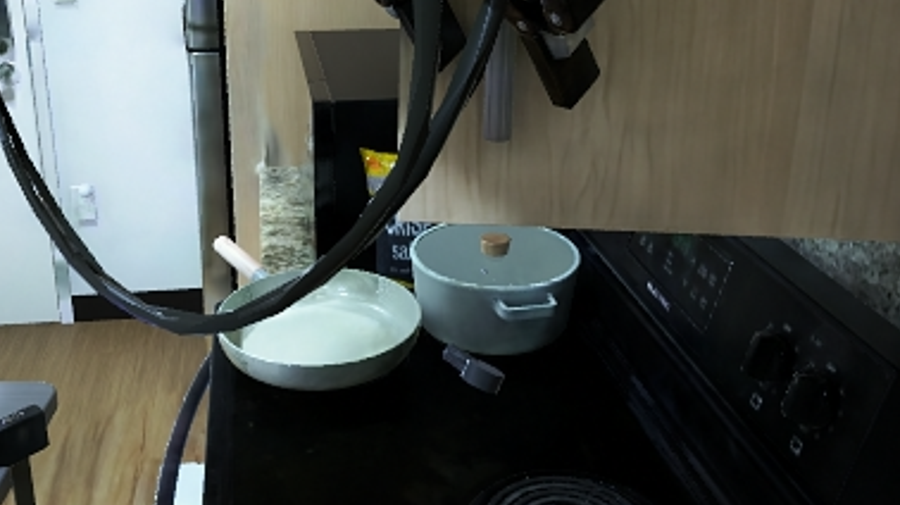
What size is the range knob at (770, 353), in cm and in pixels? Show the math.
True size ≈ 5.0 cm
Edge pixels: (760, 380), (779, 333)
Apparent size = √((779 − 760)² + (380 − 333)²) = 51 px
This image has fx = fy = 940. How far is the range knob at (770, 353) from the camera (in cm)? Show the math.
Depth = focal length × true size ÷ apparent size = 940 × 5.0 ÷ 51 = 92.2 cm
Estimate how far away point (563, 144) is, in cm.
42.8
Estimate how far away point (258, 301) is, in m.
0.229
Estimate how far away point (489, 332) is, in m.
1.290
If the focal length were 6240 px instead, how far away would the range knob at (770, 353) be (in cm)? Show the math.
Depth = focal length × true size ÷ apparent size = 6240 × 5.0 ÷ 51 = 611.8 cm
